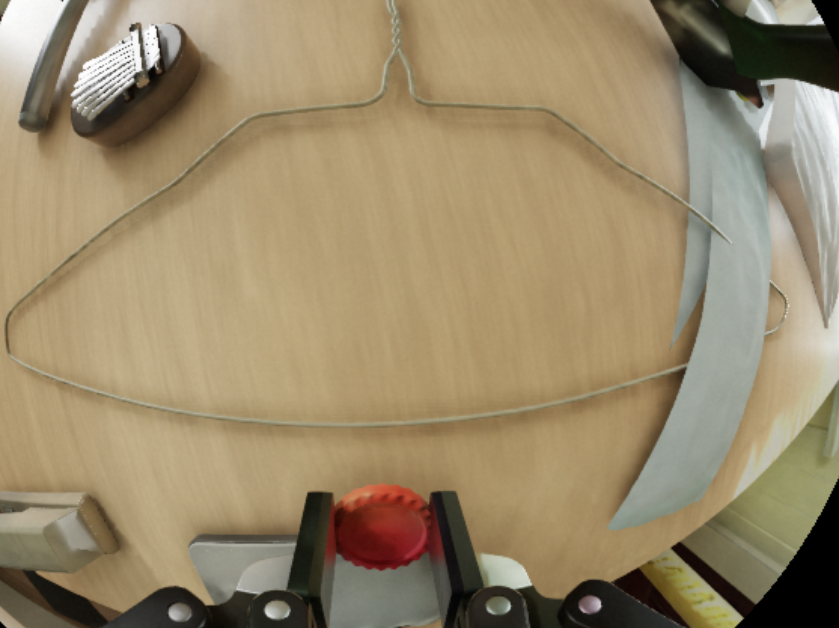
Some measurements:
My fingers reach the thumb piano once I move 98 millimetres left, 143 millimetres up and 39 millimetres forward.
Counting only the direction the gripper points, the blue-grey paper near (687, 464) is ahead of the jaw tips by 10 millimetres.
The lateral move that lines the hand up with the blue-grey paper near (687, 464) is 147 millimetres right.
